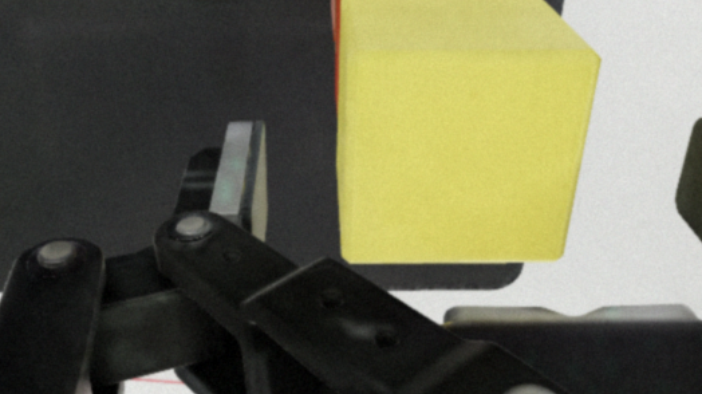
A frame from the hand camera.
Q1. How far sideways must you move the gripper to be aligned with the spot at pixel (x=633, y=278)? A rough figure will do. Tell me briefly.
A1. My estimate is 0.17 m right.

Q2. Where does the spot at pixel (x=630, y=94) sit laterally compared with the fingertips? A rough figure will do. Tell me briefly.
A2. It's 0.14 m right.

Q3. Compute the up-down displacement of the spot at pixel (x=633, y=278) from the gripper's pointing axis in the gripper frame. A rough figure will do. Tell me briefly.
A3. Target offset 0.21 m down.

Q4. Along the gripper's pointing direction, how far is the fingertip plane from the spot at pixel (x=630, y=94)? A rough figure will do. Tell me briefly.
A4. Estimated 0.24 m.

